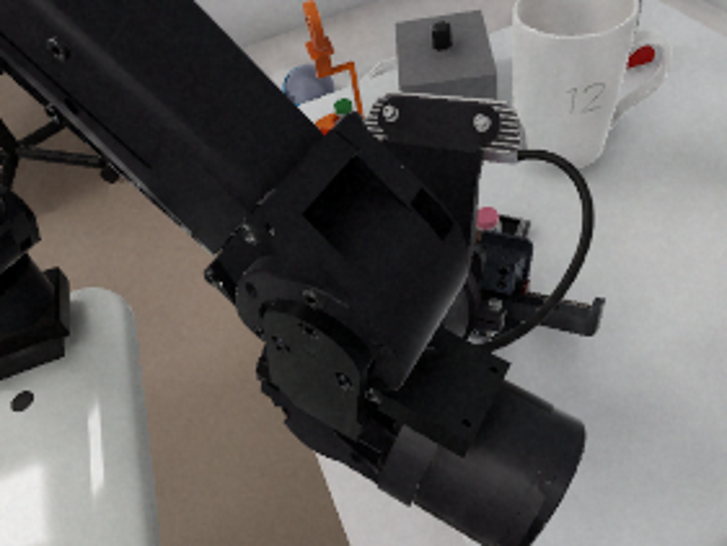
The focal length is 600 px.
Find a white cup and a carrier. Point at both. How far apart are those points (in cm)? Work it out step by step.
White cup: pixel (565, 63), depth ≈ 41.3 cm
Carrier: pixel (322, 58), depth ≈ 50.3 cm
Offset across the image ≈ 17.6 cm
Depth offset = 50.3 - 41.3 = 9.0 cm
Distance = √(offset across the image² + depth offset²) = √(17.6² + 9.0²) = 19.8 cm
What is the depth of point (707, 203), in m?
0.450
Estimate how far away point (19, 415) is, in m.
0.478
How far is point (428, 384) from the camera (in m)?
0.211
